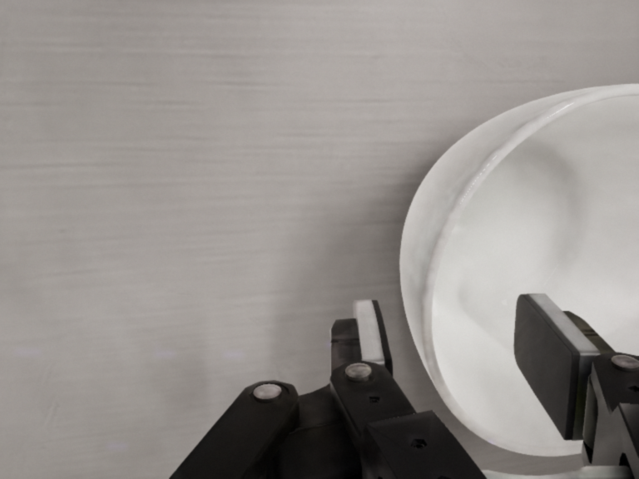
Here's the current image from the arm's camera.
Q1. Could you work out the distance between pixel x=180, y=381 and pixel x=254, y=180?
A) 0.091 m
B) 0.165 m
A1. A) 0.091 m

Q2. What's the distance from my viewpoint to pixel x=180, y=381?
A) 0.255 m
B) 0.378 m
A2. A) 0.255 m

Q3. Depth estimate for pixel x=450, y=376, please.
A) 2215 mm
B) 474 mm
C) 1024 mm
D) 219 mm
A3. D) 219 mm

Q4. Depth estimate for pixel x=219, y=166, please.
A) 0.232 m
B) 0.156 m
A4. A) 0.232 m

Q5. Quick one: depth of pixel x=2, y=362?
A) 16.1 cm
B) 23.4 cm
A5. B) 23.4 cm

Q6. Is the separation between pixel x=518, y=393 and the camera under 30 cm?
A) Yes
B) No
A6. A) Yes

